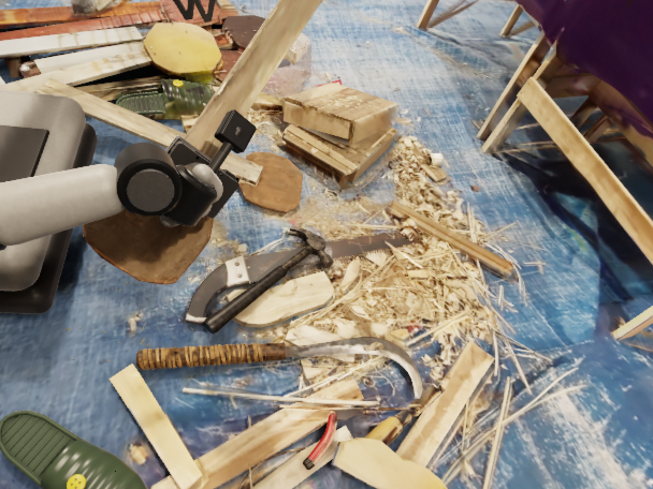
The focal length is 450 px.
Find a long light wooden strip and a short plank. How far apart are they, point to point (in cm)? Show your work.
Long light wooden strip: pixel (244, 445), depth ≈ 82.2 cm
Short plank: pixel (145, 399), depth ≈ 84.0 cm
Difference in the image plane ≈ 20.1 cm
Depth difference = 84.0 - 82.2 = 1.8 cm
Distance = sqrt(difference in the image plane^2 + depth difference^2) = sqrt(20.1^2 + 1.8^2) = 20.2 cm
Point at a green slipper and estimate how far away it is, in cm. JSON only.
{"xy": [53, 459], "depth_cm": 75.8}
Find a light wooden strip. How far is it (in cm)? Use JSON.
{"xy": [452, 401], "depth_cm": 94.3}
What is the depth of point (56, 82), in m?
1.128
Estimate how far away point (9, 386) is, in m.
0.831
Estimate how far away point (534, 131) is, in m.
1.536
